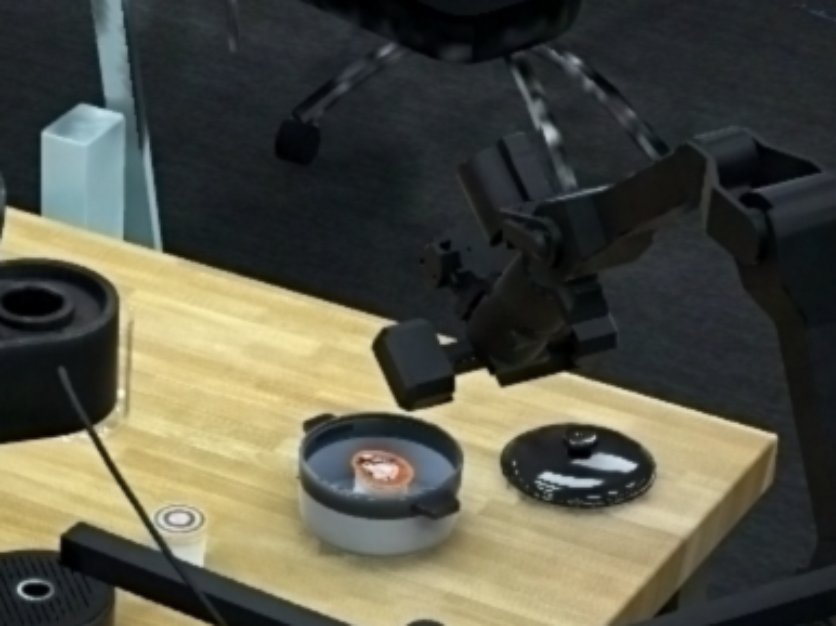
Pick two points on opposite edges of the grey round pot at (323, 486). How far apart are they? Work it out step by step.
True size ≈ 12.1 cm
Edges: (298, 485), (461, 485)
Size in pixels = 461 - 298 = 163 px
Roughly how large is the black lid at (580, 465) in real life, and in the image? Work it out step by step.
True size ≈ 12.0 cm
Edges: (500, 465), (656, 465)
Size in pixels = 656 - 500 = 156 px
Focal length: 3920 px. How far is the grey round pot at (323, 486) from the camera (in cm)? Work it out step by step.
Depth = focal length · true size / size in pixels = 3920 · 12.1 / 163 = 291.0 cm
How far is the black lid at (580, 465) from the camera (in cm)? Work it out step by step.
Depth = focal length · true size / size in pixels = 3920 · 12.0 / 156 = 301.5 cm
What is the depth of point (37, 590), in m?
2.88
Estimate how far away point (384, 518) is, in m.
2.90
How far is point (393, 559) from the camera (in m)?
2.94
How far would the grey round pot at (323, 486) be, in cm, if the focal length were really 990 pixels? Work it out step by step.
Depth = focal length · true size / size in pixels = 990 · 12.1 / 163 = 73.5 cm
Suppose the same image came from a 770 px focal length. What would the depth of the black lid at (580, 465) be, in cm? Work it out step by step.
Depth = focal length · true size / size in pixels = 770 · 12.0 / 156 = 59.2 cm
